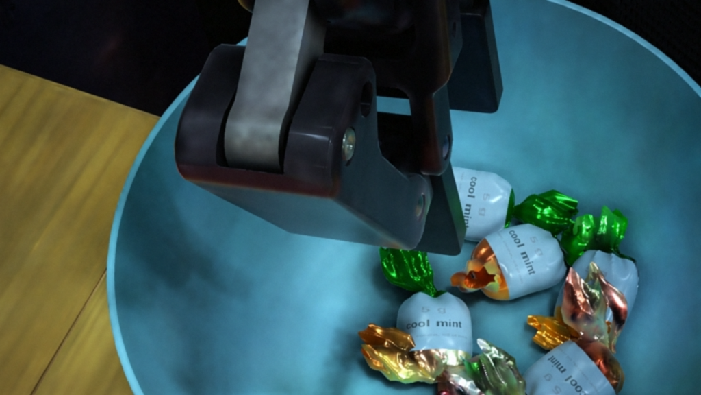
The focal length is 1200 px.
- How far does the mint @ [437, 321] lie from the point of view of this shot?
A: 1.7 inches B: 13.9 inches C: 6.9 inches D: 3.4 inches
- B
- Looking from the camera, how much further away is pixel [101, 276] than pixel [691, 341]?
A: 4.2 inches B: 2.4 inches C: 7.5 inches D: 1.3 inches
- B
- Let me know the depth of pixel [251, 111].
A: 3.4 inches B: 7.3 inches
- B
- how far is pixel [101, 276] from the mint @ [437, 321] in real life
A: 0.5 inches B: 4.5 inches C: 2.1 inches D: 1.0 inches
- B
- distance camera pixel [539, 273]
A: 14.2 inches B: 9.6 inches
- A
- Of pixel [90, 51] and pixel [612, 28], which one is farther from the camera?
A: pixel [90, 51] B: pixel [612, 28]
- A
- What's the camera depth reading for pixel [563, 393]?
A: 13.3 inches B: 7.3 inches C: 24.2 inches
- A
